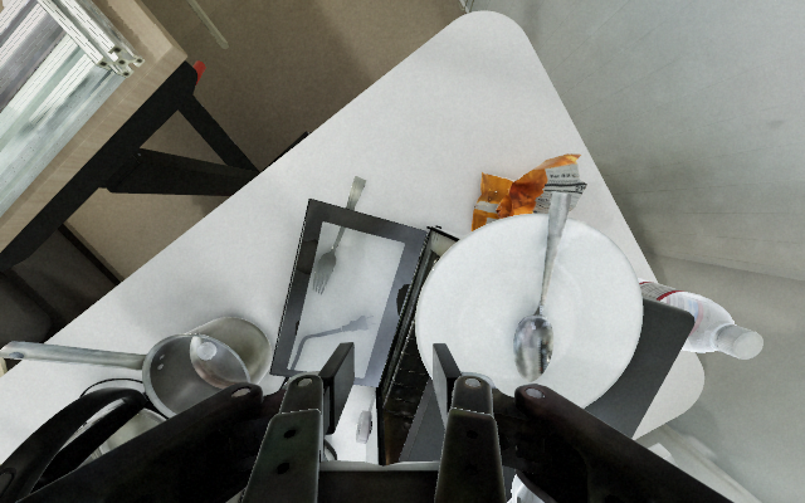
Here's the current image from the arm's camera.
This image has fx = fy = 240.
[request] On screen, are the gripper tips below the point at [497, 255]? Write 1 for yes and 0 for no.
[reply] 1
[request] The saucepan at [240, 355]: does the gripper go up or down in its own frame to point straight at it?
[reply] down
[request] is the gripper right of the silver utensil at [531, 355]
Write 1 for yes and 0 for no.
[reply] 0
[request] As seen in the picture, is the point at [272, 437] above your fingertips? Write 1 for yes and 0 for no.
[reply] 0
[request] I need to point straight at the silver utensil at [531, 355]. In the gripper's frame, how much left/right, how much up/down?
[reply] 10.9 cm right and 2.7 cm down
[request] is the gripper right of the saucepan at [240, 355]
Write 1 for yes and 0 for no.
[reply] 1
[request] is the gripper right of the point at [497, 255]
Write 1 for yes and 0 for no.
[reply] 0
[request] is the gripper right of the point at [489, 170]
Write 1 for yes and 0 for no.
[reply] 0
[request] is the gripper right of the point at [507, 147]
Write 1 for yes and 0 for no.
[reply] 0
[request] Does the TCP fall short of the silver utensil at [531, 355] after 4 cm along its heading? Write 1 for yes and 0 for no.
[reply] 1
